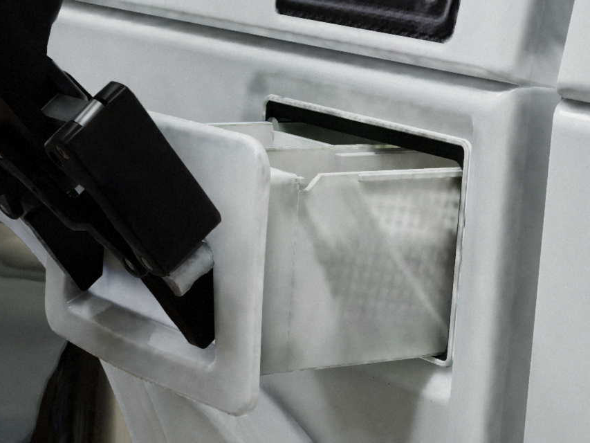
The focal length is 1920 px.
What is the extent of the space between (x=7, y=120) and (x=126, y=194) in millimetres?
52

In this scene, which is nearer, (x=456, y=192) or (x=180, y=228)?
(x=180, y=228)

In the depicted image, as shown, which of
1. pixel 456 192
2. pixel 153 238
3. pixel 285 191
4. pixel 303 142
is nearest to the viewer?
pixel 153 238

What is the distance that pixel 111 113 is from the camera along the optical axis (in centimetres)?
57.7

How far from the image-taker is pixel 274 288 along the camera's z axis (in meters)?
0.641

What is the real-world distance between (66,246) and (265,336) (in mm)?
100

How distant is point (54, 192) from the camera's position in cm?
61.6

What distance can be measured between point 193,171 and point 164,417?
0.161 metres

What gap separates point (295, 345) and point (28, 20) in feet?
0.473

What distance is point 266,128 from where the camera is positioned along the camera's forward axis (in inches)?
30.05

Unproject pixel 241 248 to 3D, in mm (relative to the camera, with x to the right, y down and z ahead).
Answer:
(-17, 9, 621)

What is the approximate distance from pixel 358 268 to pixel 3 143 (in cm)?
13.0

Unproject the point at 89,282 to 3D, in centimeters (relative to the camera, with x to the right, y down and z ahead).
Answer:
(-7.6, 2.2, 71.2)

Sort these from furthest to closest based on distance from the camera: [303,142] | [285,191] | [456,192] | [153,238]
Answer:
[303,142] → [456,192] → [285,191] → [153,238]

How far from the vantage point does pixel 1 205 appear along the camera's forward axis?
693mm

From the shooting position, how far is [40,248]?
85.6 centimetres

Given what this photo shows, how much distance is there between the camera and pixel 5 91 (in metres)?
0.593

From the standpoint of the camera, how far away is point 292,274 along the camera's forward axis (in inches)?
25.37

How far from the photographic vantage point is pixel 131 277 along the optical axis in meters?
0.697

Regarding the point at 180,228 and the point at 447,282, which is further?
the point at 447,282

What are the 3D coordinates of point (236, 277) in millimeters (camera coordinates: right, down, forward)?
(-19, 18, 625)

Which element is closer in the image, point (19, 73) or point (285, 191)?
point (19, 73)

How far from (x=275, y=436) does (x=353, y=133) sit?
4.77 inches
